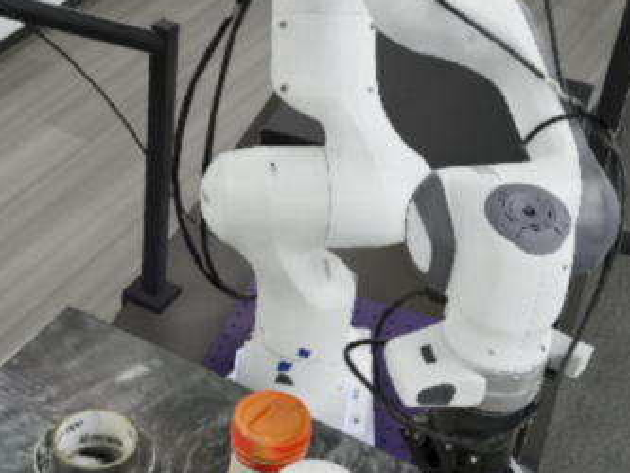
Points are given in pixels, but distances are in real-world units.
spatial distance the spot at pixel (33, 413) to the spot at pixel (50, 10): 0.46 m
the spot at pixel (311, 227) distance from viewpoint: 1.39 m
dist the spot at pixel (311, 227) to the spot at pixel (407, 466): 0.28 m
camera depth of the spot at pixel (50, 10): 1.50 m
the spot at pixel (110, 455) depth value: 1.33 m
the spot at pixel (173, 252) vs the spot at pixel (33, 413) closest: The spot at pixel (33, 413)
range to the spot at pixel (203, 371): 1.50 m
